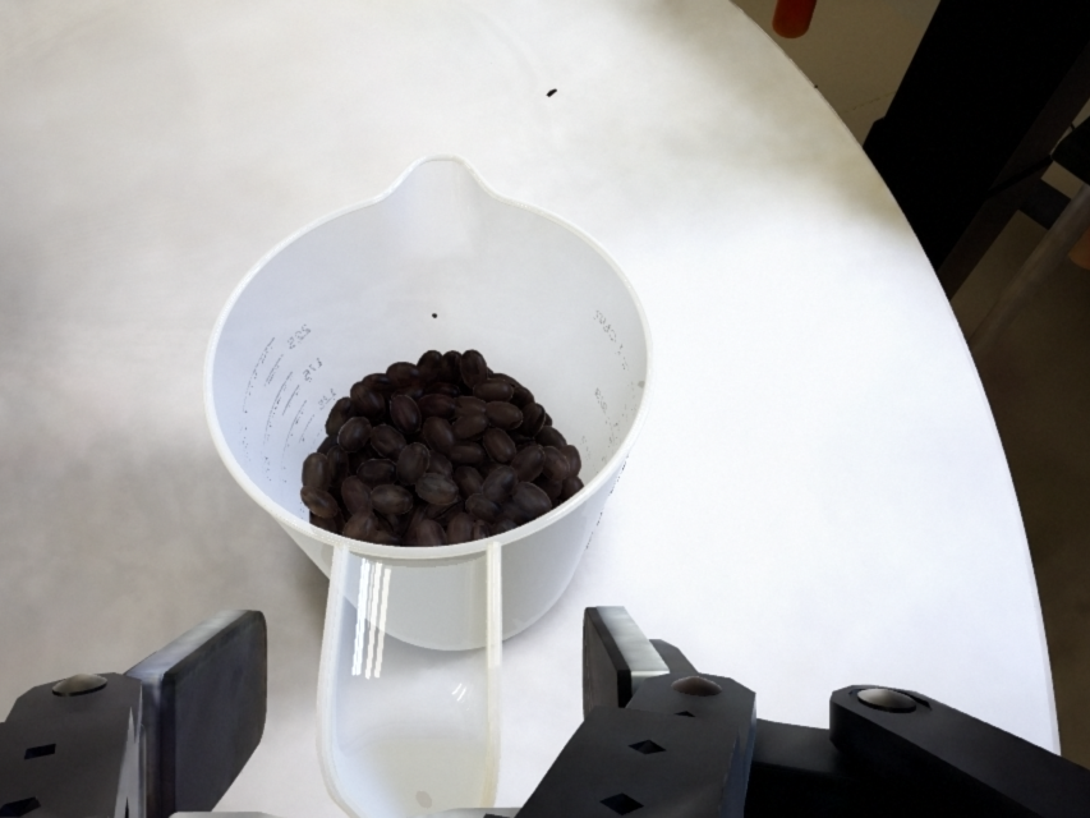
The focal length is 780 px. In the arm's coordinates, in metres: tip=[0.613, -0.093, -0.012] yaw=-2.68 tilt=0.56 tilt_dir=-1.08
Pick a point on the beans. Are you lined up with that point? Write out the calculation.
Beans: at (483, 439)
Where the gripper would land: (452, 724)
Gap right in the picture: about 0.009 m
Gap up in the picture: about 0.063 m
Picture right, in the arm's axes = (cos(yaw), sin(yaw)) = (cos(-2.68), sin(-2.68)) = (-0.895, -0.445)
Picture up, in the arm's axes = (-sin(yaw), cos(yaw)) = (0.445, -0.895)
Move = gap right * picture right + gap up * picture up = 0.009 * (-0.895, -0.445) + 0.063 * (0.445, -0.895) = (0.020, -0.060) m
New position = tip + move = (0.613, -0.093) + (0.020, -0.060) = (0.633, -0.153) m
Length of the move = sqrt(0.020^2 + (-0.060)^2) = 0.063 m
Lined up (within 0.02 m)? 0.063 >= 0.02, so no
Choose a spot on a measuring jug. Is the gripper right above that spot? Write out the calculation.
Measuring jug: at (417, 295)
Where the gripper would land: (452, 724)
Gap right in the picture: about -0.007 m
Gap up in the picture: about 0.087 m
Picture right, in the arm's axes = (cos(yaw), sin(yaw)) = (cos(-2.68), sin(-2.68)) = (-0.895, -0.445)
Picture up, in the arm's axes = (-sin(yaw), cos(yaw)) = (0.445, -0.895)
Move = gap right * picture right + gap up * picture up = -0.007 * (-0.895, -0.445) + 0.087 * (0.445, -0.895) = (0.045, -0.075) m
New position = tip + move = (0.613, -0.093) + (0.045, -0.075) = (0.658, -0.168) m
Length of the move = sqrt(0.045^2 + (-0.075)^2) = 0.087 m
Lined up (within 0.02 m)? 0.087 >= 0.02, so no
